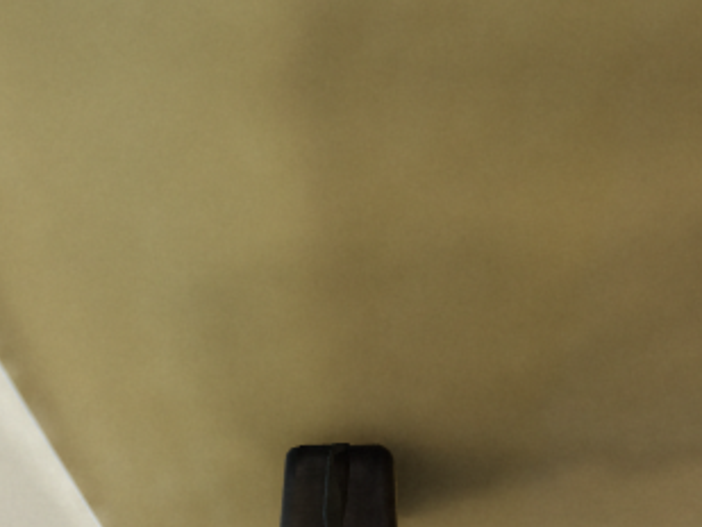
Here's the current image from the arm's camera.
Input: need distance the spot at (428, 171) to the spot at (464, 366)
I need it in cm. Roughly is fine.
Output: 3
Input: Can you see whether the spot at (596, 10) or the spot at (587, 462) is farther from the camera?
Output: spot at (587, 462)
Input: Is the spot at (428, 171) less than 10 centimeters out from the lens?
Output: Yes.
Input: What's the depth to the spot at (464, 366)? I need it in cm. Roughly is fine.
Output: 10
